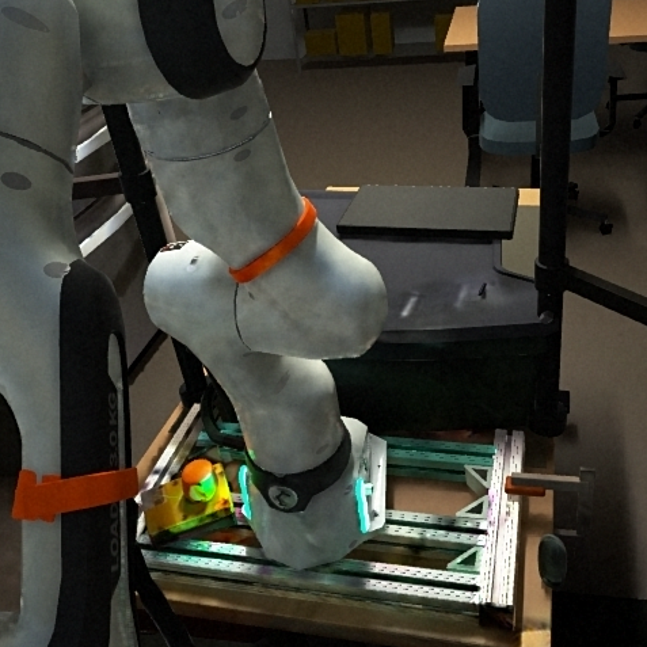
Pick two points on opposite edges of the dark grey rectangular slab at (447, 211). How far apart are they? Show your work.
Physical size ≈ 29.7 cm
Edges: (344, 210), (516, 213)
Size in the image = √((516 − 344)² + (213 − 210)²) = 172 px
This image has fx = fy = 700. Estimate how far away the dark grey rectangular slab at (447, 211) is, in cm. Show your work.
Depth = focal length × physical size ÷ size in the image = 700 × 29.7 ÷ 172 = 120.9 cm
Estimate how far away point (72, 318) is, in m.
0.314
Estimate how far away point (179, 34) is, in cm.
39.6
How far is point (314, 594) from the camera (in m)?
0.821
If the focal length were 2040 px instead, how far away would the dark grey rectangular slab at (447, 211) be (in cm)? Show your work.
Depth = focal length × physical size ÷ size in the image = 2040 × 29.7 ÷ 172 = 352.3 cm
